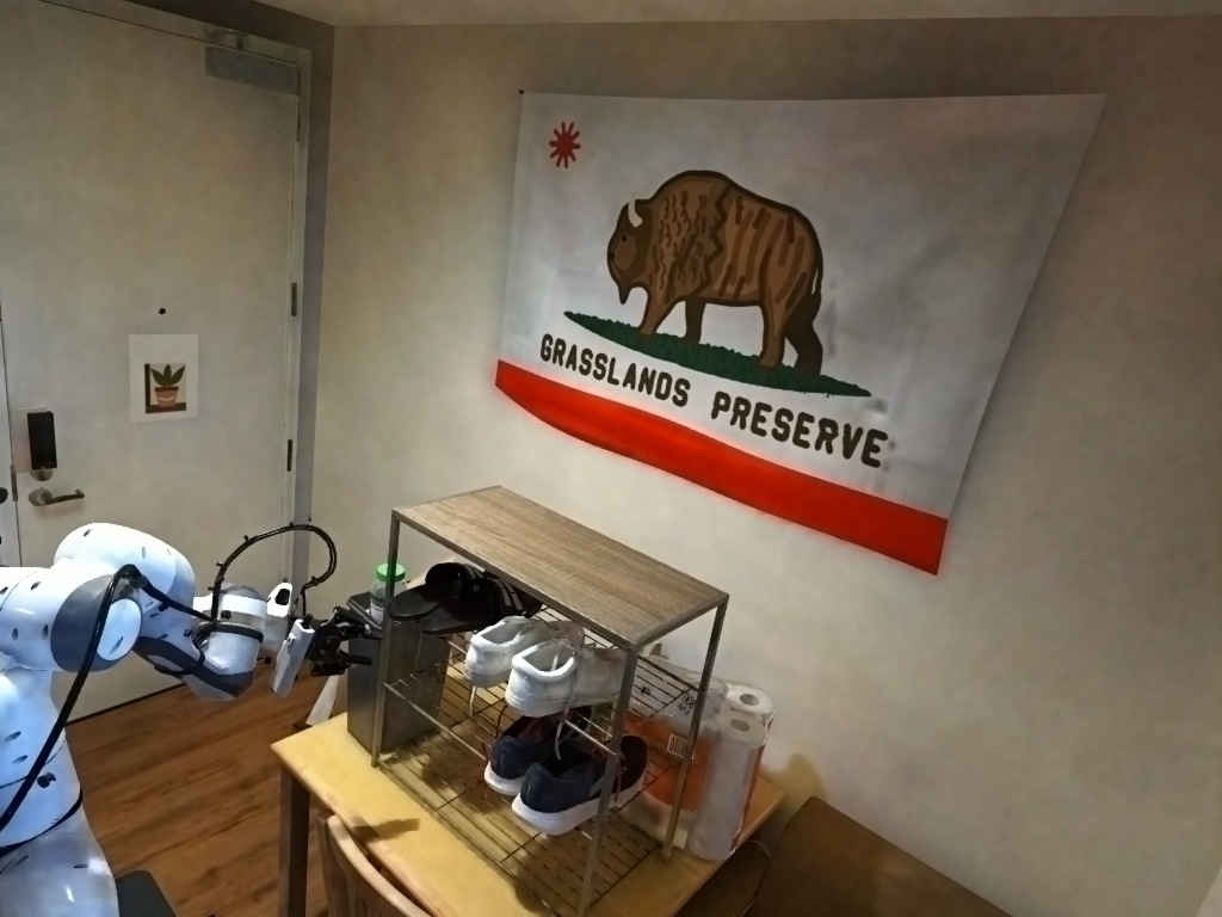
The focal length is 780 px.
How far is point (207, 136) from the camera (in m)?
2.488
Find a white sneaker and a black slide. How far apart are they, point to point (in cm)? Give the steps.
White sneaker: pixel (536, 674), depth: about 132.6 cm
Black slide: pixel (434, 588), depth: about 169.1 cm
Difference across the image: about 27.0 cm
Depth difference = 169.1 - 132.6 = 36.5 cm
Total distance = sqrt(difference across the image^2 + depth difference^2) = sqrt(27.0^2 + 36.5^2) = 45.4 cm
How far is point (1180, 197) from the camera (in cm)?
126.6
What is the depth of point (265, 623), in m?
1.337
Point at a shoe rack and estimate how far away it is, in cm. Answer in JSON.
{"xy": [556, 543], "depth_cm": 154.4}
